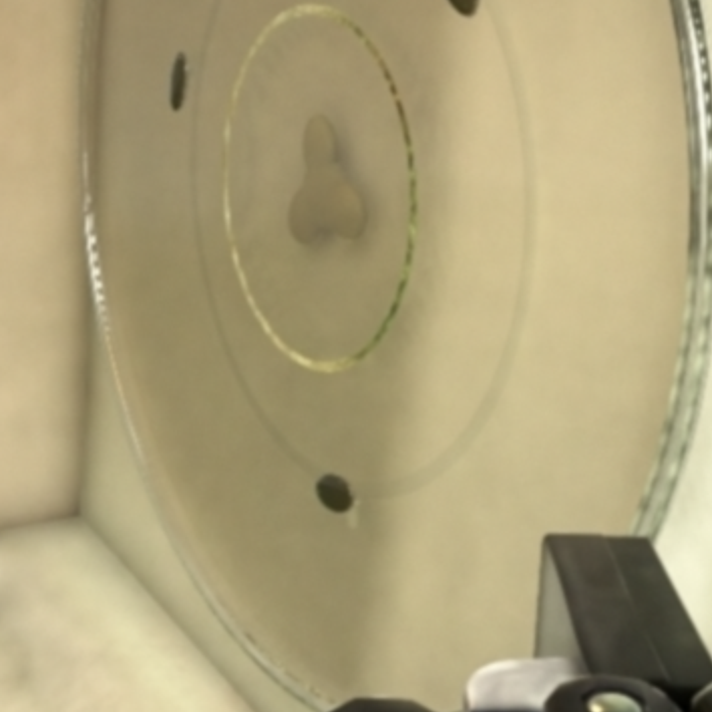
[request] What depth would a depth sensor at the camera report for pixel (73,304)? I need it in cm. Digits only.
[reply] 47.0
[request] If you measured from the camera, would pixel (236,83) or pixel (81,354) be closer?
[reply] pixel (236,83)
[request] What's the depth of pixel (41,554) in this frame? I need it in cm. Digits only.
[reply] 47.4
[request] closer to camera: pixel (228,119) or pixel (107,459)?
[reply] pixel (228,119)
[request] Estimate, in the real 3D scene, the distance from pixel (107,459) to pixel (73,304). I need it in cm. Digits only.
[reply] 5.3
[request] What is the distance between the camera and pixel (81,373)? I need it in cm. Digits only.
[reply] 48.1
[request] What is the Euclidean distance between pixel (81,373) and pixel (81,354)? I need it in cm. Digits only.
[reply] 0.7
